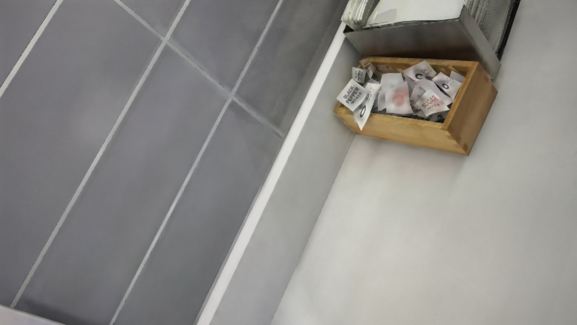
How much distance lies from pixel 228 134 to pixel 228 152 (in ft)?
0.07

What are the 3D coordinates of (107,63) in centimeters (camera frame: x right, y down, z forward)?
(-17.3, -9.4, 50.0)

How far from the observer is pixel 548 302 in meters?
0.48

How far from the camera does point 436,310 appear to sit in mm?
543

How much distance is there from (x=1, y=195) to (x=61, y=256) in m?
0.08

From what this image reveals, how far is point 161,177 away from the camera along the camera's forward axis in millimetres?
559

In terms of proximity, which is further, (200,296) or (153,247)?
(200,296)

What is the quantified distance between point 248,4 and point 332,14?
0.477ft

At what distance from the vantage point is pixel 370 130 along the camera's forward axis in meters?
0.69

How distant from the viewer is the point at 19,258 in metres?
0.47

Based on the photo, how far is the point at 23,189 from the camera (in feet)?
1.52

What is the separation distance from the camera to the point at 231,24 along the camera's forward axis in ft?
1.94

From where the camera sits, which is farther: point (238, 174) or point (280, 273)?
point (280, 273)

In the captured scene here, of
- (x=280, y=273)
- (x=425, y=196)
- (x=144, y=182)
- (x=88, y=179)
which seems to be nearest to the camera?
(x=88, y=179)

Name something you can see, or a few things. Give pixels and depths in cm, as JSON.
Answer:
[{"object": "white packet", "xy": [397, 95], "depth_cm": 64.4}, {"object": "sugar packet", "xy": [427, 101], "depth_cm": 60.7}, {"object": "metal napkin holder", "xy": [454, 36], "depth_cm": 59.2}]

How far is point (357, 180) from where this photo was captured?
696mm

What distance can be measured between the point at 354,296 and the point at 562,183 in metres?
0.25

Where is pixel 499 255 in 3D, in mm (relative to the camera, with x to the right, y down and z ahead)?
(213, 93, 529)
